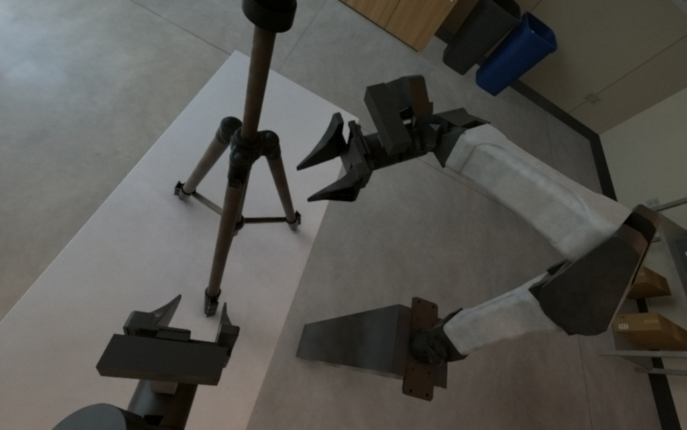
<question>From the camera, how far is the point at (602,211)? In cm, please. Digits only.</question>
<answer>27.5</answer>
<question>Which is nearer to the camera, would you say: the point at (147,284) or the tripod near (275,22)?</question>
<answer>tripod near (275,22)</answer>
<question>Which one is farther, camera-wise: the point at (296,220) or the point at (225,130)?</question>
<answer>point at (296,220)</answer>
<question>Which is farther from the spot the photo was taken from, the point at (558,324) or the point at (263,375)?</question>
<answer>point at (263,375)</answer>
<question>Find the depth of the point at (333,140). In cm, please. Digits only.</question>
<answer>43.1</answer>
